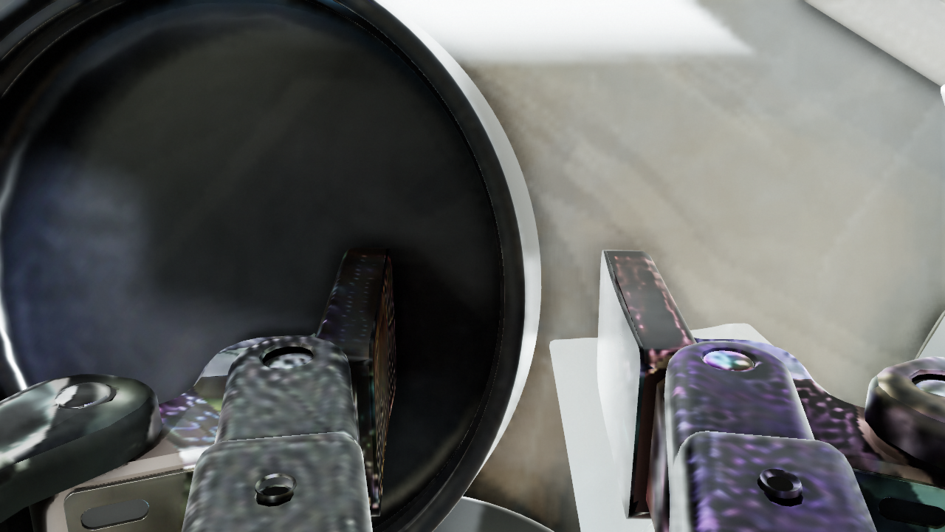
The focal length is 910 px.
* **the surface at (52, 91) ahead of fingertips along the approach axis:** 18mm
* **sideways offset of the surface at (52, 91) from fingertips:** left: 70mm
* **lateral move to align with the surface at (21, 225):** left: 76mm
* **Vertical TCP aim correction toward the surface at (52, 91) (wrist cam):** up
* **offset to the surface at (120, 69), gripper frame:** left: 59mm; up: 33mm; forward: 18mm
